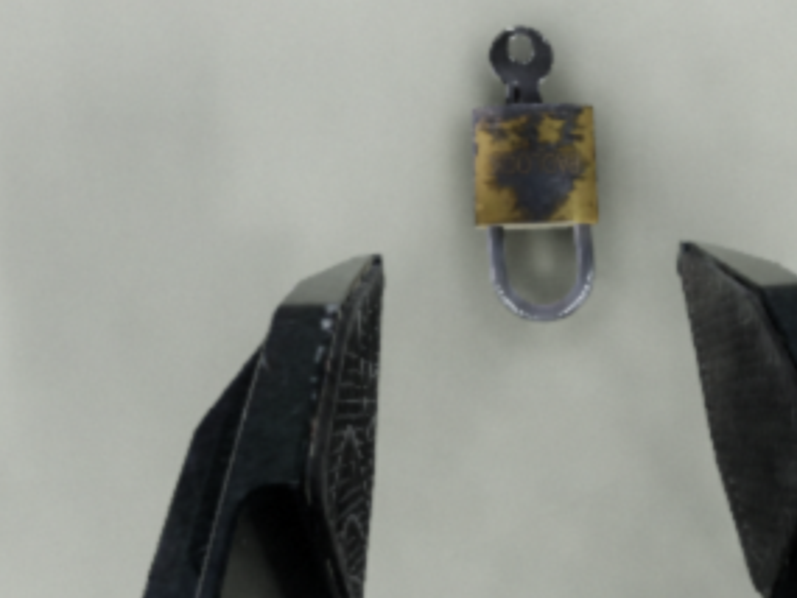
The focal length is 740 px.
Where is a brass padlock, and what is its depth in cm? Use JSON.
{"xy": [546, 160], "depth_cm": 14.1}
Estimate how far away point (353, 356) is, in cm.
8.0
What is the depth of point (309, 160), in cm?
15.4
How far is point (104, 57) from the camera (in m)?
0.156
